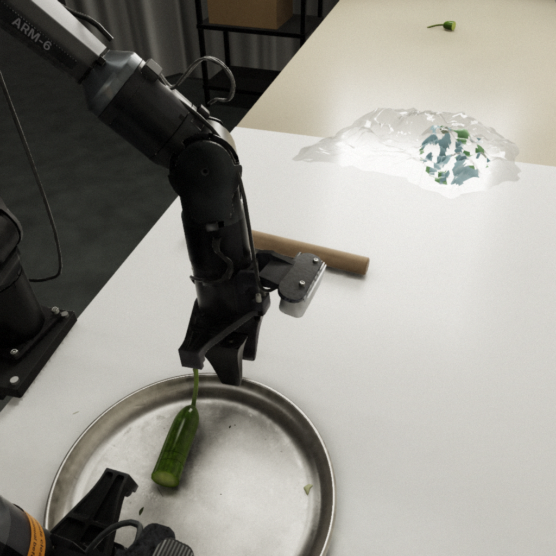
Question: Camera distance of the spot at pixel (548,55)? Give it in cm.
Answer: 141.8 cm

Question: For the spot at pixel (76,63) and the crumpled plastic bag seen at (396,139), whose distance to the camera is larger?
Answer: The crumpled plastic bag seen at (396,139)

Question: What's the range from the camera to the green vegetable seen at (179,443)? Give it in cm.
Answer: 49.7 cm

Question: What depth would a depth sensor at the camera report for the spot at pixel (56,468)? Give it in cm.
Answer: 50.6 cm

